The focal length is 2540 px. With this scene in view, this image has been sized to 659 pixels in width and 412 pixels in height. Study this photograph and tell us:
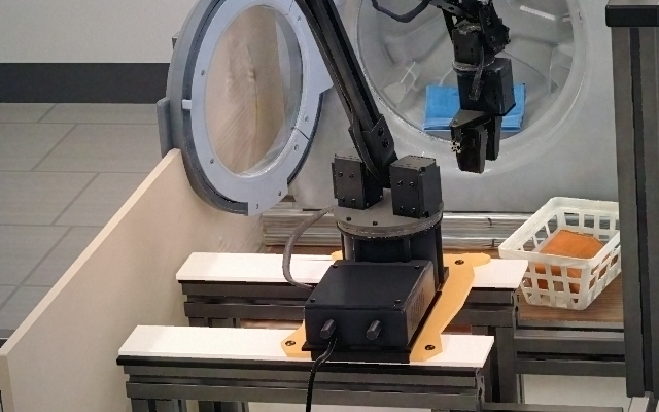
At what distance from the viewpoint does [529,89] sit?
2685mm

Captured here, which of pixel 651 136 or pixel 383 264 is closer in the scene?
pixel 651 136

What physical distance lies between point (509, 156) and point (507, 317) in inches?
12.78

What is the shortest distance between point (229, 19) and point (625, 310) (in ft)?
1.688

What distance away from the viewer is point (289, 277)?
227.8 cm

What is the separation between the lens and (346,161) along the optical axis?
2.256m

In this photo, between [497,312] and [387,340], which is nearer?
[387,340]

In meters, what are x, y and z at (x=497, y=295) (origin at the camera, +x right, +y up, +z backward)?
(0.154, -0.081, -2.320)

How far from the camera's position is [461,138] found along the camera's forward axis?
7.693 feet

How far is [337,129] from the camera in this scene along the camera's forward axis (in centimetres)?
262.3

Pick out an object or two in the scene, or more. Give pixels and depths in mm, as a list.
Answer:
- white plastic basket (555,204): 2572 mm

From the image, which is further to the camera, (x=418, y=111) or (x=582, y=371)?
(x=418, y=111)

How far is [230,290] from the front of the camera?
7.830 feet

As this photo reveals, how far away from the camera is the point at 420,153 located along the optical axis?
8.635 feet

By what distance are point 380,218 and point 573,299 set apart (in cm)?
31.0

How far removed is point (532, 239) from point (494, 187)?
0.108m

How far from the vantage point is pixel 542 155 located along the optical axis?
8.461 ft

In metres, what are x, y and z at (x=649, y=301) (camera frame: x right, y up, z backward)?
(0.273, -0.081, -2.168)
